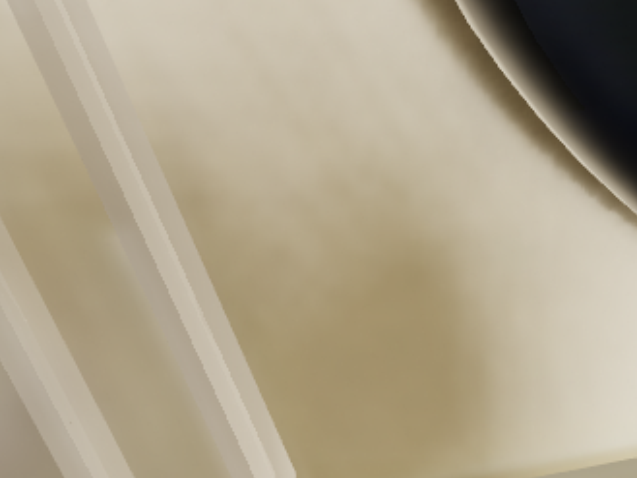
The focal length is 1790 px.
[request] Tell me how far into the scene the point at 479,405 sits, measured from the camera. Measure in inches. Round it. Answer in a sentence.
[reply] That's 9 in.
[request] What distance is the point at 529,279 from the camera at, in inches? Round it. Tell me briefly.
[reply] 9 in, roughly.
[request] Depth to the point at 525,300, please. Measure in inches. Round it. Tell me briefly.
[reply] 9 in.
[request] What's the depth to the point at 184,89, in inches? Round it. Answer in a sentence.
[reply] It's 8 in away.
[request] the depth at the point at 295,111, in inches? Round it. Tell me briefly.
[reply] Estimated at 8 in.
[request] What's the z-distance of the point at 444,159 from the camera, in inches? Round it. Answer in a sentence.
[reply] That's 8 in.
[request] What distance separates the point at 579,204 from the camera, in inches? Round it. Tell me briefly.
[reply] 8 in, roughly.
